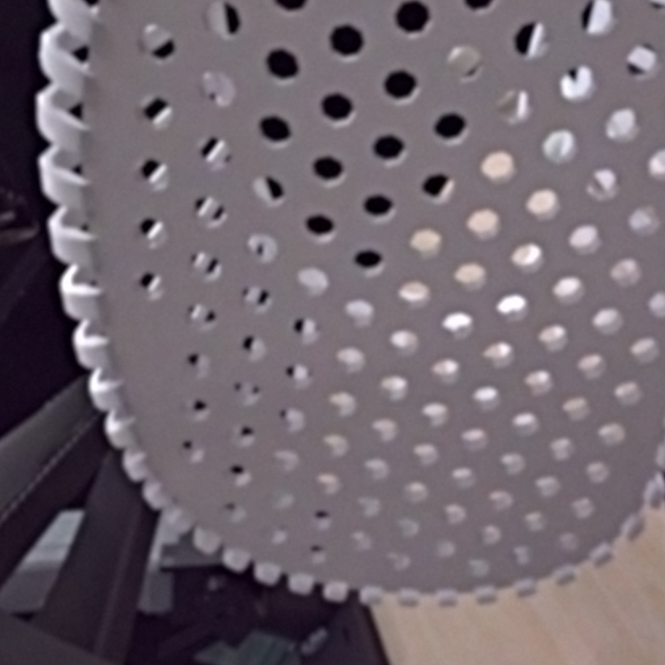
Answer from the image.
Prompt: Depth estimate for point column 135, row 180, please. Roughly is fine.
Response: That's 6 centimeters.

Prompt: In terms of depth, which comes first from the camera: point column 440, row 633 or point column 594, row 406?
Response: Point column 594, row 406 is closest.

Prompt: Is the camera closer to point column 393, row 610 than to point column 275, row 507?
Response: no

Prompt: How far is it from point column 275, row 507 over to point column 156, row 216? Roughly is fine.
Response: ~5 centimeters

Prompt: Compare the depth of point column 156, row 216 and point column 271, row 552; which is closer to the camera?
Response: I'd say point column 156, row 216.

